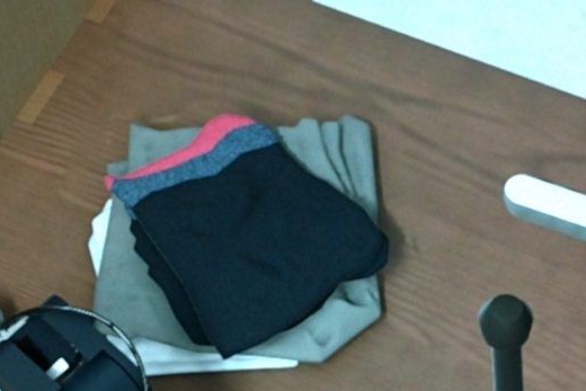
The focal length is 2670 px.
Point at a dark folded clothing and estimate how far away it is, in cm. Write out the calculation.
Position in the image: (263, 245)
Opposite edges: (153, 281), (317, 176)
Span in the image = √((317 − 153)² + (281 − 176)²) = 195 px
Actual span ≈ 20.0 cm
Distance from the camera = focal length × actual span ÷ span in the image = 2670 × 20.0 ÷ 195 = 273.8 cm
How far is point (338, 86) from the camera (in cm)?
291.7
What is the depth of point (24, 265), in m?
2.799
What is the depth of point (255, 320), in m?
2.662
